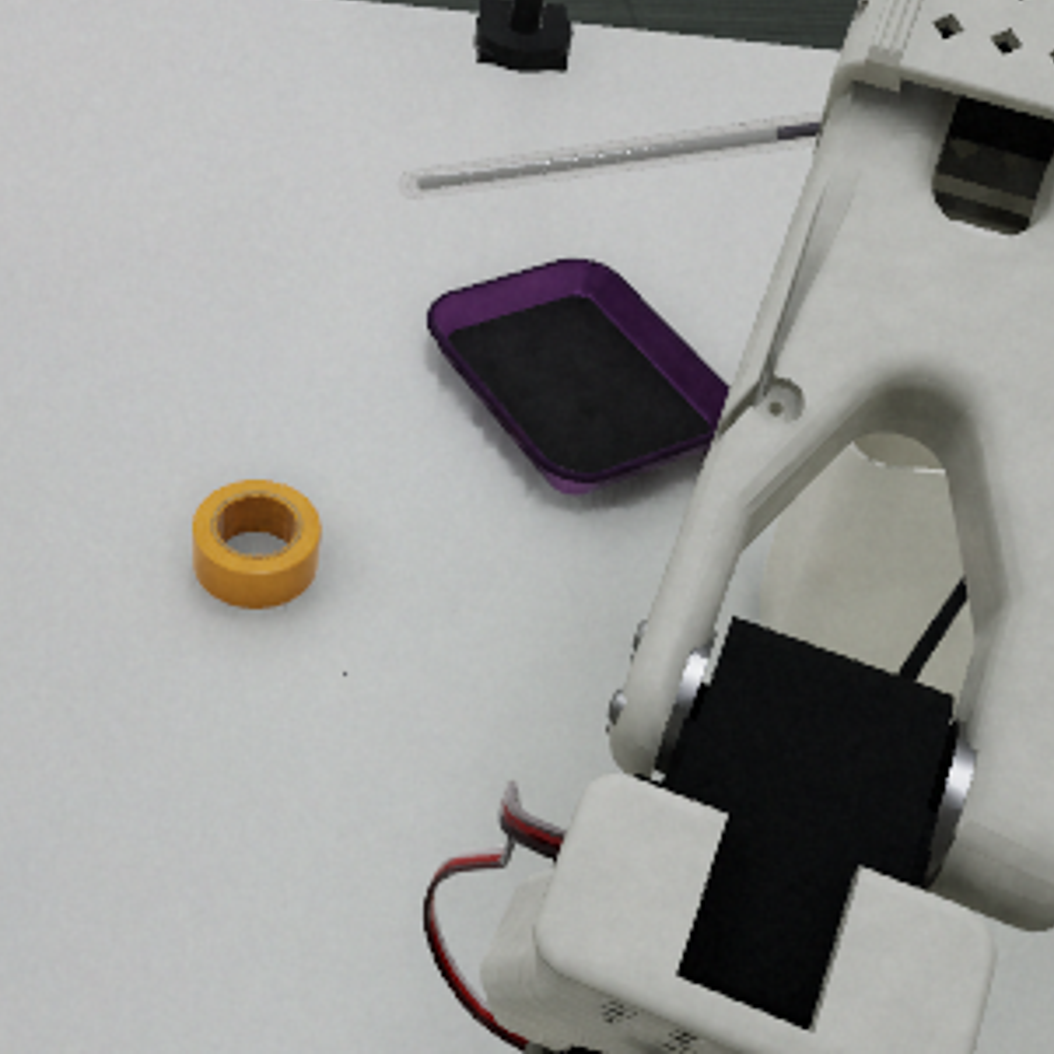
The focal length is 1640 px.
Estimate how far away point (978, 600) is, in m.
0.22
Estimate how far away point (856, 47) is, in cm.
23.5
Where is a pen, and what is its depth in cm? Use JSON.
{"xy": [611, 155], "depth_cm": 44.6}
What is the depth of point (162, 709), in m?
0.49
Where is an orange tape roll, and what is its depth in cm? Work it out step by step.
Pixel: (208, 555)
Edges: (257, 479), (257, 609)
Apparent span = 609 − 479 = 130 px
True span ≈ 4.4 cm
Distance = focal length × true span / apparent span = 1640 × 4.4 / 130 = 55.5 cm
